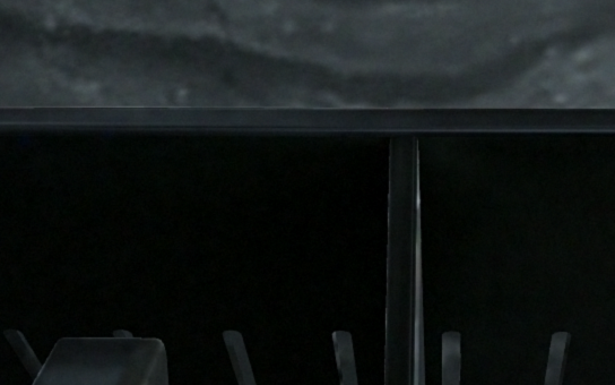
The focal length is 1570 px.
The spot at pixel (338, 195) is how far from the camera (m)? The depth is 0.120m.
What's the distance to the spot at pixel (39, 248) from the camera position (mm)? 130mm, roughly.
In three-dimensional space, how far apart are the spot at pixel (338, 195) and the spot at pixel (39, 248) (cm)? About 2.7cm apart.
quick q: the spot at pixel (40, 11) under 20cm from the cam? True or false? false
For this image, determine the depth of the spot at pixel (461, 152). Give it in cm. Its depth is about 11.3cm.
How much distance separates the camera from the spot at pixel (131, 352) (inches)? The spot at pixel (131, 352) sits about 3.9in away.
